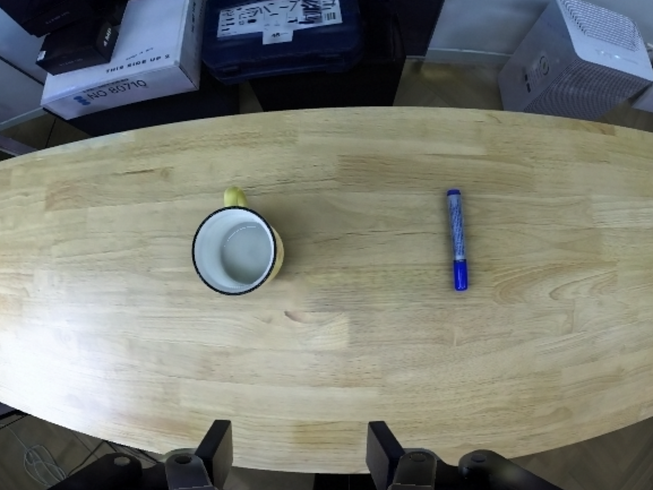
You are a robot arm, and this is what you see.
### Depth ordering question: the tool case at x=266, y=40 in front of the yellow mug at x=247, y=250 relative to the camera? Answer yes or no.
no

### I'm trying to tell which is farther from the camera, the air purifier at x=549, y=63 or the white carton at x=143, y=59.
the air purifier

### Which of the two, pixel x=185, y=282 or pixel x=212, y=216, is further from the camera?
pixel x=185, y=282

### I want to know how far the yellow mug at x=247, y=250 is from the white carton at x=143, y=59. In inches, please.
21.5 inches

### Under 10 inches from the camera, pixel x=319, y=155? Answer yes or no.
no

### What's the 3D distance the tool case at x=266, y=40 to the air purifier at x=549, y=63? In inches, please.
30.8 inches

